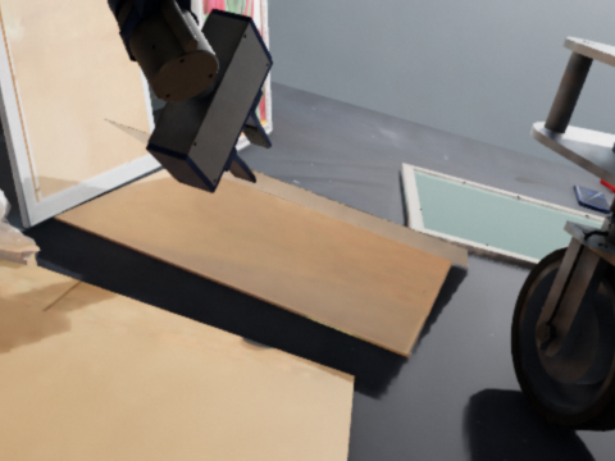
Tell which is farther away: the surface at (50, 402) or the blue slab at (587, 197). Use a full sentence. -> Between the surface at (50, 402) and the blue slab at (587, 197), the greater distance from the camera belongs to the blue slab at (587, 197).
How far does the blue slab at (587, 197) sit from the surface at (50, 402)? Use a full sentence. -> The 3D distance between the surface at (50, 402) and the blue slab at (587, 197) comes to 1382 mm.
Depth reading at the surface at (95, 228)? Use a full sentence. -> From the viewpoint of this photo, the surface at (95, 228) is 969 mm away.
